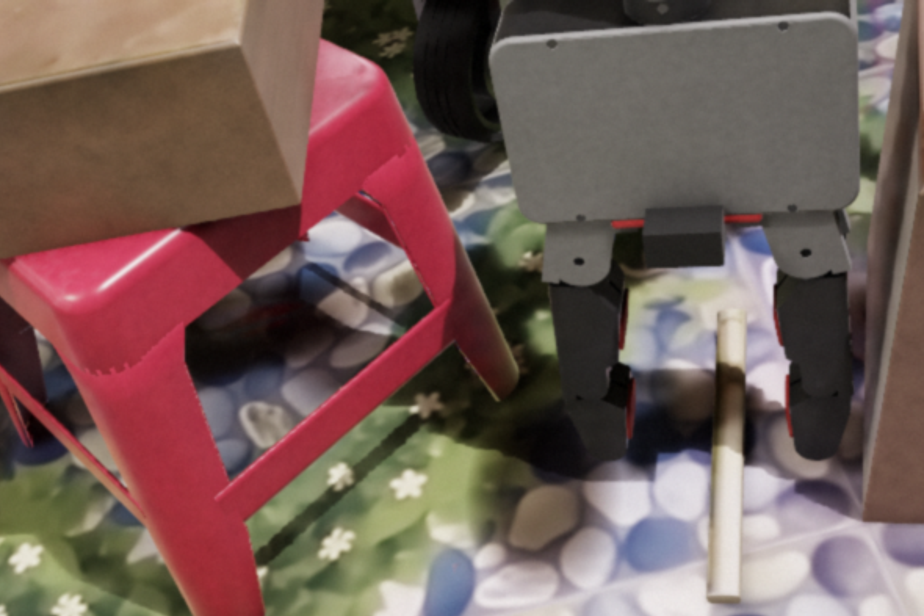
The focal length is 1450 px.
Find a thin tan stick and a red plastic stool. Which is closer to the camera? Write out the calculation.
Thin tan stick: at (722, 467), depth ≈ 88.9 cm
Red plastic stool: at (126, 375), depth ≈ 76.1 cm
Depths: 76.1 < 88.9
Answer: red plastic stool
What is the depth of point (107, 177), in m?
0.726
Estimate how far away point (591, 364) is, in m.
0.841
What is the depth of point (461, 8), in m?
1.049
